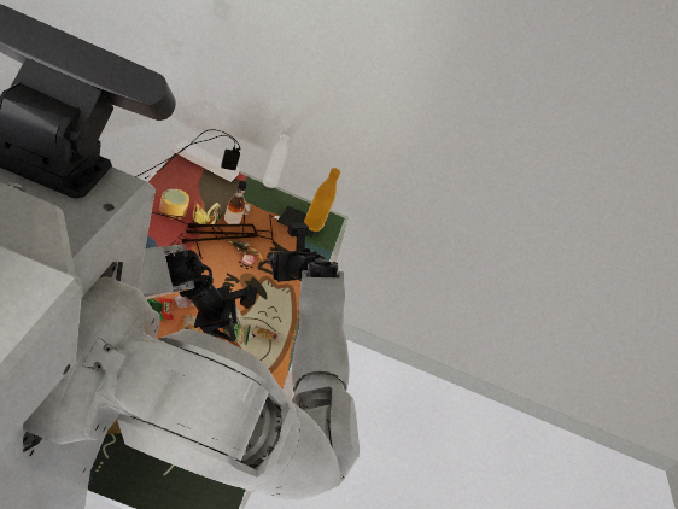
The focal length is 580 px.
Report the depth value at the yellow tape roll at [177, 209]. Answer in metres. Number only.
1.62
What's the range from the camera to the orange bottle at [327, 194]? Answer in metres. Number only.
1.71
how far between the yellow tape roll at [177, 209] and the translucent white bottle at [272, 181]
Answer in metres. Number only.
0.36
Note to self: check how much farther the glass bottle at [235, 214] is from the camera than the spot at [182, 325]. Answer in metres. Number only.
0.30
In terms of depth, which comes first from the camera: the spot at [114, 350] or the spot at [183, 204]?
spot at [114, 350]
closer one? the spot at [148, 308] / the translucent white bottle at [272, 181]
spot at [148, 308]
